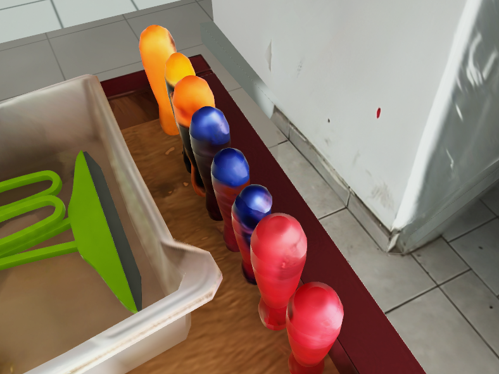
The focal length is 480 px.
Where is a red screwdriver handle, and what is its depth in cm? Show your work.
Location: (312, 340)
Edge pixels: (286, 327), (336, 338)
Span in pixels = sqrt((336 - 286)**2 + (338 - 327)**2) = 51 px
Real span ~ 2.6 cm
Distance from the camera = focal length * real span / span in pixels = 480 * 2.6 / 51 = 24.5 cm
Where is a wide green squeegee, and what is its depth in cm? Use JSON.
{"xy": [103, 247], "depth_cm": 35.9}
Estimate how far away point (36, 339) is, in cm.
32.1
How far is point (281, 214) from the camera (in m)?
0.261
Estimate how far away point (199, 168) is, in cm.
34.1
